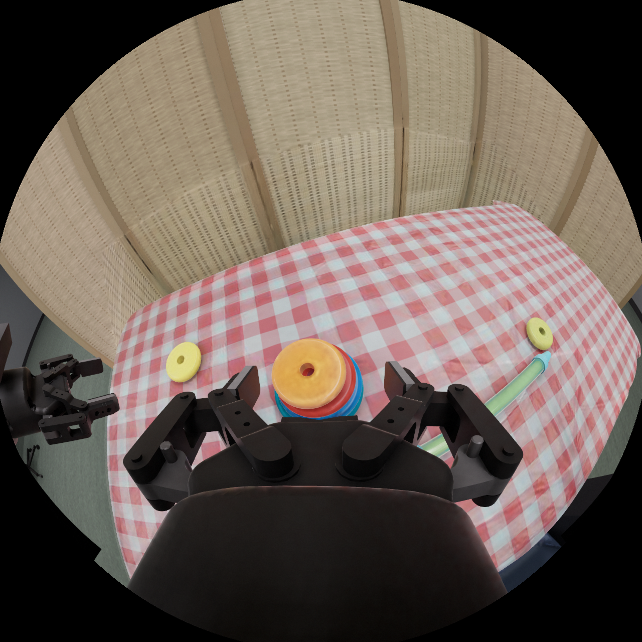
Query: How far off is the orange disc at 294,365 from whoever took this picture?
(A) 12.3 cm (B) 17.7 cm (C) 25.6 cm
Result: (C)
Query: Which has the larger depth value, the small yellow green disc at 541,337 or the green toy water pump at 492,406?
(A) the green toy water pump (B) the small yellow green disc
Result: (B)
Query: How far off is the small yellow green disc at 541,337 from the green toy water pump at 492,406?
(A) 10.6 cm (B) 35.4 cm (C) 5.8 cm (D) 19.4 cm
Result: (D)
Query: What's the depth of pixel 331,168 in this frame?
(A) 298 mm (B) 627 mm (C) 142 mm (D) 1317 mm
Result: (B)
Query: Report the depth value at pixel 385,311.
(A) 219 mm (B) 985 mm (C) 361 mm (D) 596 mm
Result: (C)
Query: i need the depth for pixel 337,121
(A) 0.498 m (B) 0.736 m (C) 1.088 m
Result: (A)
